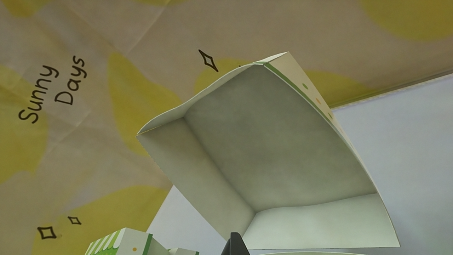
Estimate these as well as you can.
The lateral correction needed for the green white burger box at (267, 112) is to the right.
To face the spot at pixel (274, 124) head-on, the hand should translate 1.0 inches right and 0.9 inches up.
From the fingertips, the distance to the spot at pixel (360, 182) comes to 3.9 inches.
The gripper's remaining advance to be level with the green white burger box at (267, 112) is 3.2 inches.
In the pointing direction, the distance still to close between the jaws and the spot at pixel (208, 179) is 4.0 inches.
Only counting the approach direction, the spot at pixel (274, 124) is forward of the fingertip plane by 3.2 inches.
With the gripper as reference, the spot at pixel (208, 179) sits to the left.
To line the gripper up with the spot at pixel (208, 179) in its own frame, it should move 0.8 inches left and 1.2 inches down.
